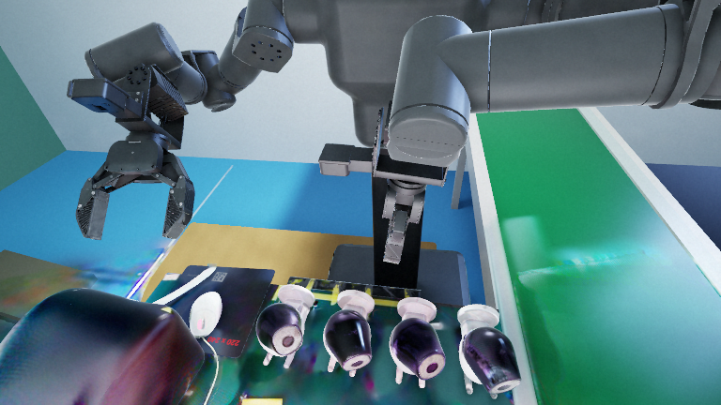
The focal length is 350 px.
Question: How much distance lies between the white computer mouse at (200, 320) and point (414, 310), point to point?
A) 0.44 metres B) 0.19 metres C) 0.29 metres D) 0.12 metres
Answer: A) 0.44 metres

Question: The white computer mouse at (200, 320) — depth?
A) 1.24 metres B) 0.72 metres
Answer: B) 0.72 metres

Question: So which is further, point (520, 97) or point (230, 231)?
A) point (520, 97) B) point (230, 231)
Answer: B) point (230, 231)

Question: Depth order question: does point (713, 249) come after point (324, 114) going away from the camera?
A) No B) Yes
Answer: A) No

Question: Find the depth of point (291, 307).
A) 0.65 metres B) 0.92 metres C) 1.87 metres D) 1.31 metres
Answer: A) 0.65 metres

Question: How far is point (463, 348) from where the picture was taken?
A) 0.61 metres B) 2.45 metres C) 1.22 metres
Answer: A) 0.61 metres

Question: In the actual world, point (463, 348) is how far from point (713, 249)?
A) 0.73 metres B) 1.35 metres
Answer: A) 0.73 metres

